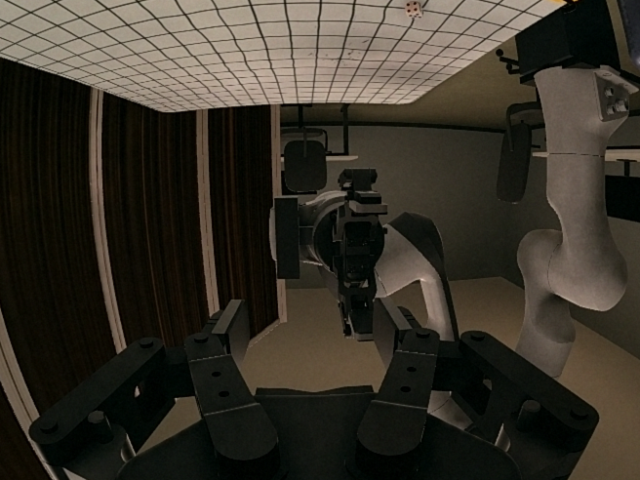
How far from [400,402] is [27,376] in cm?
68.8

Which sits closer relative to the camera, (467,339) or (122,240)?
(467,339)

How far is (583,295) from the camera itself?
0.396 meters

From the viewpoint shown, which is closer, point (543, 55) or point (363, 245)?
point (363, 245)

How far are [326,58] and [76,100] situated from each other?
24.65 inches

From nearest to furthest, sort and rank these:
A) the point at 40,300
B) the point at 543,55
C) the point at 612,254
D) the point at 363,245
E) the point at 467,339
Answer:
the point at 467,339
the point at 363,245
the point at 612,254
the point at 543,55
the point at 40,300

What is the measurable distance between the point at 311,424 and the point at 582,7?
25.48 inches

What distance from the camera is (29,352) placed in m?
0.432

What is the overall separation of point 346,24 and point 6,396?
0.788 meters

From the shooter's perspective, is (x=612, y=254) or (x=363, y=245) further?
(x=612, y=254)

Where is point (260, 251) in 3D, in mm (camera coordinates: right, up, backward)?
(-278, -53, -1529)

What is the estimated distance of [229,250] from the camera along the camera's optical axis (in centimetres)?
131.1

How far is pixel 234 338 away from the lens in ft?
0.395

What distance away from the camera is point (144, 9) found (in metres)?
0.252

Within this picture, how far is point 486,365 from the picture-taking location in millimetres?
87

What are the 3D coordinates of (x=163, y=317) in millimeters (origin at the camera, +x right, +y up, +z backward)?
(-517, -262, -1005)

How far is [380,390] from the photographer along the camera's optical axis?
0.232 feet

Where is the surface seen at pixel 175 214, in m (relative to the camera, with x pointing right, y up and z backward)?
(-0.483, 0.084, -1.038)

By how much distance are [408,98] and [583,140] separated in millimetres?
447

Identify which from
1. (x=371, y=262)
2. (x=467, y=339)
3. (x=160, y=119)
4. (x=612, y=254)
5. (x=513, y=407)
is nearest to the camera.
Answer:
(x=513, y=407)

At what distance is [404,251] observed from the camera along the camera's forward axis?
44.8cm

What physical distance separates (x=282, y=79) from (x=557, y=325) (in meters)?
0.676

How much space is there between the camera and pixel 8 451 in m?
0.335
